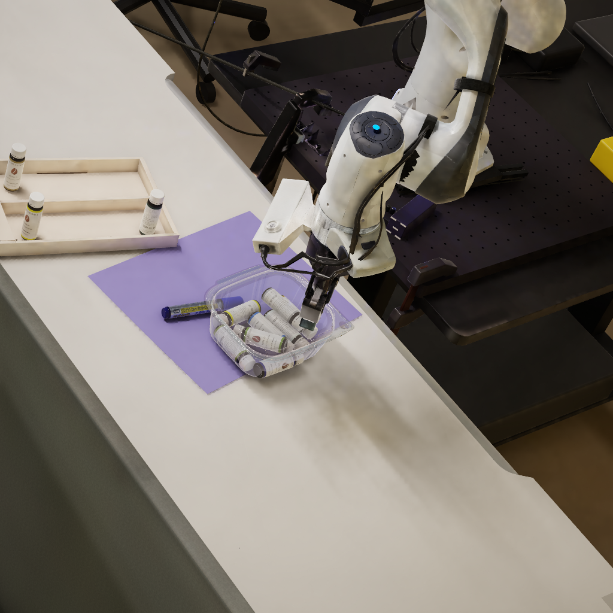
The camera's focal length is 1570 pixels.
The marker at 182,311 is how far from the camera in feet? 7.3
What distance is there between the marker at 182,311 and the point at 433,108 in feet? 1.8
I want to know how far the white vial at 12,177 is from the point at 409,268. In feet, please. 2.0
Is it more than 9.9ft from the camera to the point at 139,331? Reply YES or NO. NO
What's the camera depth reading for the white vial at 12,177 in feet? 7.6
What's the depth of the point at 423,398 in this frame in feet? 7.5
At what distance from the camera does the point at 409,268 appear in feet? 7.9
